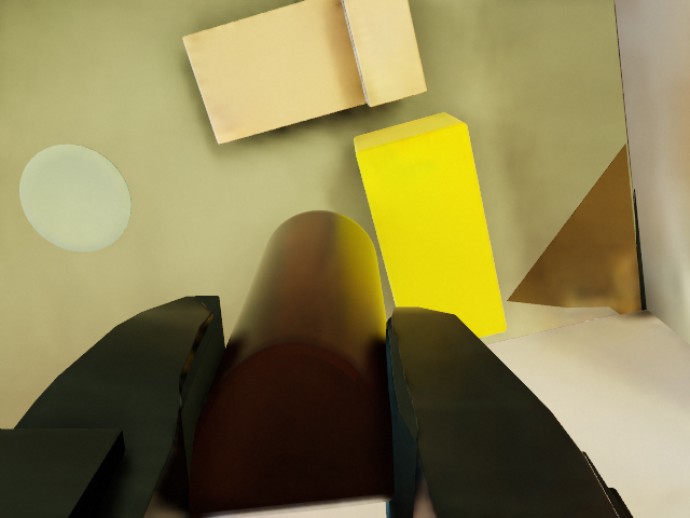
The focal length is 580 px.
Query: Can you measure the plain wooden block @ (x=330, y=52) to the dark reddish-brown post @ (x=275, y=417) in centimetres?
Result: The distance is about 11.1 cm.
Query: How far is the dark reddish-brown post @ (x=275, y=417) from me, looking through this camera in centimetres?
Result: Close to 6.9 cm.
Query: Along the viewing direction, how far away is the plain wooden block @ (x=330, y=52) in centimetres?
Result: I'd estimate 15.2 cm.
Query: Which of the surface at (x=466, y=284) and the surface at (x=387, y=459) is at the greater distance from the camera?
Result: The surface at (x=466, y=284) is the farther one.
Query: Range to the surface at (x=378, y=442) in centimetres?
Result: About 6.6 cm from the camera.
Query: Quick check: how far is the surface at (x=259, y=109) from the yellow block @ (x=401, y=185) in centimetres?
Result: I get 4.4 cm.
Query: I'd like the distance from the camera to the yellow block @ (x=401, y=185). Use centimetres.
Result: It's roughly 14.8 cm from the lens.
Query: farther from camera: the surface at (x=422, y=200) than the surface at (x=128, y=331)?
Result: Yes.
